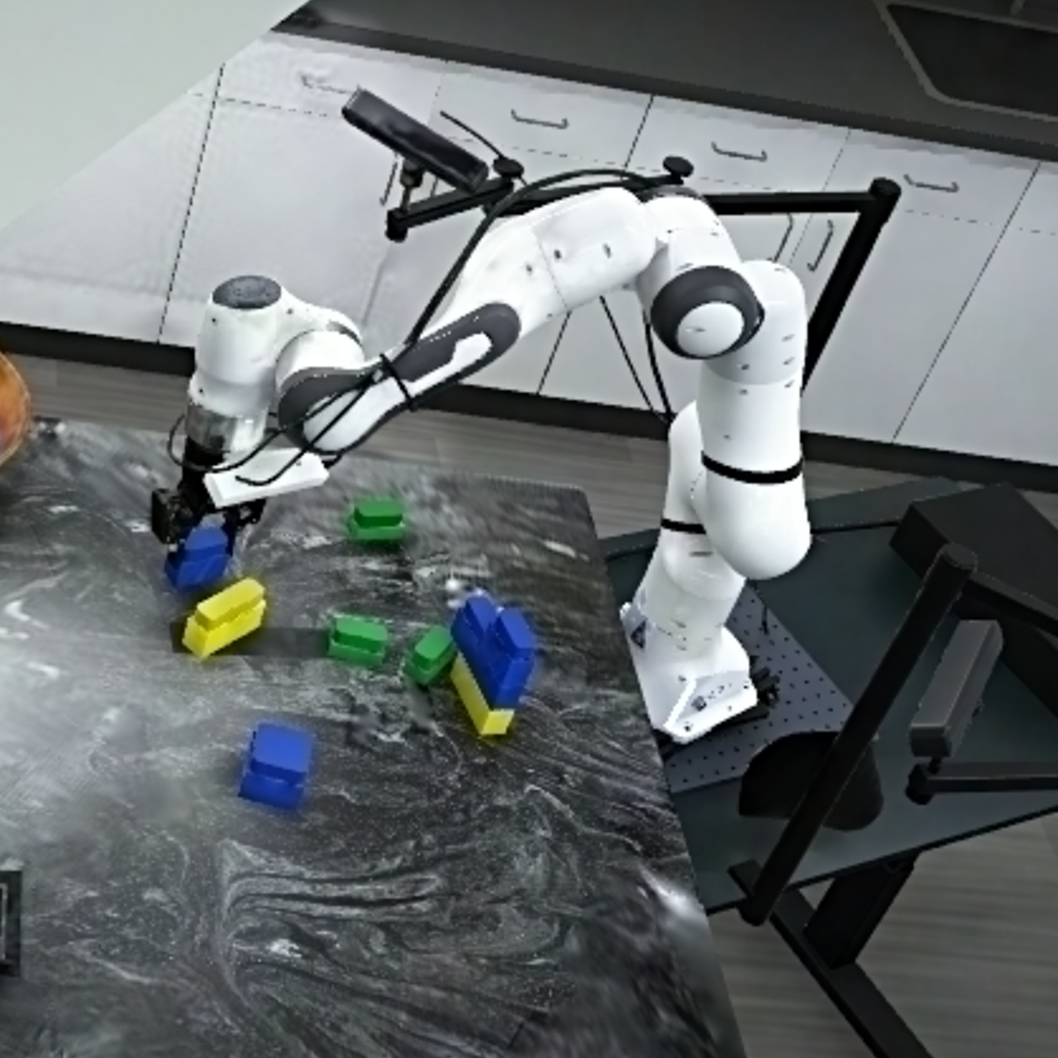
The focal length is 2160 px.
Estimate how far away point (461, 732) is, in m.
2.379
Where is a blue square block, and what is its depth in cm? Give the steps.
Position in the image: (274, 778)
Edges: (267, 804), (285, 729)
Apparent span = √((285 - 267)² + (804 - 729)²) = 77 px
True span ≈ 7.9 cm
Depth = focal length × true span / apparent span = 2160 × 7.9 / 77 = 221.6 cm
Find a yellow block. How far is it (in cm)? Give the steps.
Position in the image: (229, 616)
Edges: (182, 641), (262, 596)
Apparent span = √((262 - 182)² + (641 - 596)²) = 92 px
True span ≈ 10.2 cm
Depth = focal length × true span / apparent span = 2160 × 10.2 / 92 = 239.5 cm
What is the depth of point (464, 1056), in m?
2.048
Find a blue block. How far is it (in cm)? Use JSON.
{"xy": [203, 563], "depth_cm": 243.0}
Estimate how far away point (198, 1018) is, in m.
2.012
